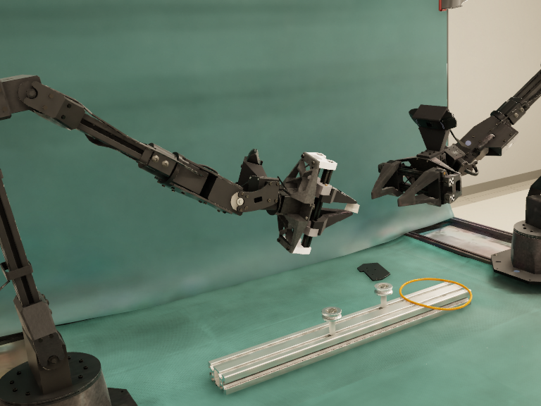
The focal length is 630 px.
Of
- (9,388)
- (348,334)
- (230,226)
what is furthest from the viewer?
(230,226)

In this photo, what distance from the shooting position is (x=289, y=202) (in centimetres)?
91.9

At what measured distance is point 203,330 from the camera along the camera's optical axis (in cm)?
112.8

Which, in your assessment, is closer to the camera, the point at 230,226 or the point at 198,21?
the point at 198,21

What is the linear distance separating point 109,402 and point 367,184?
86.2cm

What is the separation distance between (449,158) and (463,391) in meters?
0.403

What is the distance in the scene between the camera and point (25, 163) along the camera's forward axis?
112.0cm

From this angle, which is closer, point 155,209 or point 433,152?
point 433,152

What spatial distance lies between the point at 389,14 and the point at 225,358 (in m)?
0.890

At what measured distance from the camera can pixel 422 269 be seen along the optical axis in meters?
1.333

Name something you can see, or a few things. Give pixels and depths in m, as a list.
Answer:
- plate [372, 269]: 1.347 m
- silver aluminium rail [402, 316]: 1.059 m

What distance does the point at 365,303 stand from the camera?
1.187m

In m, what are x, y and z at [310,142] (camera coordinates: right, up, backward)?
(0.089, 0.135, -1.395)

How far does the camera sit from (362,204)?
4.901ft

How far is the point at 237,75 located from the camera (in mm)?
1281

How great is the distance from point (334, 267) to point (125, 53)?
62.4cm

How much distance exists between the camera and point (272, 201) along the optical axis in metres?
0.886

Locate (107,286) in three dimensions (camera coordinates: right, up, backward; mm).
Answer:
(-313, -160, -1222)
